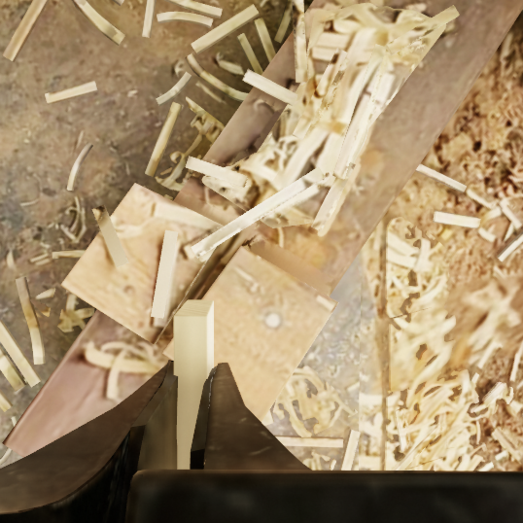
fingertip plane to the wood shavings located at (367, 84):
103 mm.
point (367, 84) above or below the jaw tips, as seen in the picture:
Above.
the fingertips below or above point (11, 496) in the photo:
Above.
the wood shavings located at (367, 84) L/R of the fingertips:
Right.
